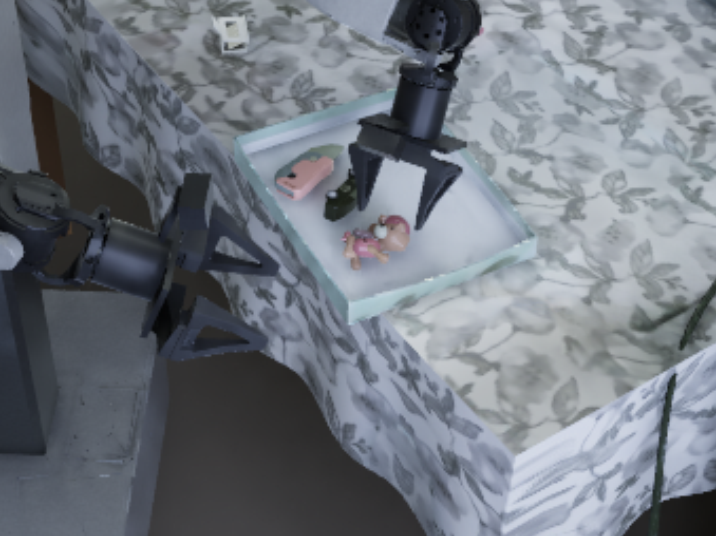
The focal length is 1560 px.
**Between the spot at pixel (x=199, y=391) and the toy figurine near (x=393, y=237), what's closest to the camera?**
toy figurine near (x=393, y=237)

**depth from camera for the spot at pixel (x=482, y=214)
Report lengths in meters. Just the number.**
1.75

**How far from the camera would you say the pink green toy near (x=309, y=169) is (meters)? Just the number.**
1.77

**Measure the toy figurine near (x=393, y=237) to the pink green toy near (x=309, y=169), straight line. Report lengths in meters. Just the number.**
0.15

**In this photo, does the spot at pixel (x=237, y=174) lie less than 0.9 metres from the point the shot was taken from? Yes or no?**
No.

**Compute the depth of the spot at pixel (x=208, y=138) in camera coordinates. Report lengths in meters. Just the number.**
1.86

